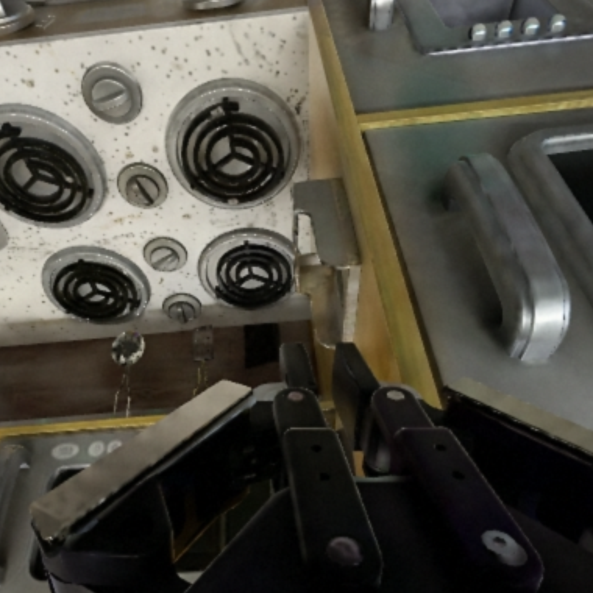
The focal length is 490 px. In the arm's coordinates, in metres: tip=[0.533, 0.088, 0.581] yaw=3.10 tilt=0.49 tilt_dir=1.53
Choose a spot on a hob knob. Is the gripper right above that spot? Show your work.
Hob knob: pixel (119, 97)
Going straight down, the gripper lands: above the picture
Error right in the picture ≈ -0.128 m
Error up in the picture ≈ -0.073 m
Picture right, in the arm's axes = (cos(yaw), sin(yaw)) = (cos(3.10), sin(3.10)) = (-0.999, 0.042)
Picture up, in the arm's axes = (-sin(yaw), cos(yaw)) = (-0.042, -0.999)
Move = error right × picture right + error up × picture up = -0.128 × (-0.999, 0.042) + (-0.073) × (-0.042, -0.999) = (0.131, 0.068) m
Target = tip + move = (0.533, 0.088) + (0.131, 0.068) = (0.664, 0.156) m
Distance to move = √(0.131² + 0.068²) = 0.148 m
Lined up (within 0.02 m)? 0.148 ≥ 0.02, so no
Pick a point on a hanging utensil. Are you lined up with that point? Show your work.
Hanging utensil: pixel (205, 353)
Going straight down, the gripper lands: above the picture
Error right in the picture ≈ -0.062 m
Error up in the picture ≈ -0.351 m
Picture right, in the arm's axes = (cos(yaw), sin(yaw)) = (cos(3.10), sin(3.10)) = (-0.999, 0.042)
Picture up, in the arm's axes = (-sin(yaw), cos(yaw)) = (-0.042, -0.999)
Move = error right × picture right + error up × picture up = -0.062 × (-0.999, 0.042) + (-0.351) × (-0.042, -0.999) = (0.077, 0.348) m
Target = tip + move = (0.533, 0.088) + (0.077, 0.348) = (0.610, 0.436) m
Distance to move = √(0.077² + 0.348²) = 0.356 m
Lined up (within 0.02 m)? 0.356 ≥ 0.02, so no
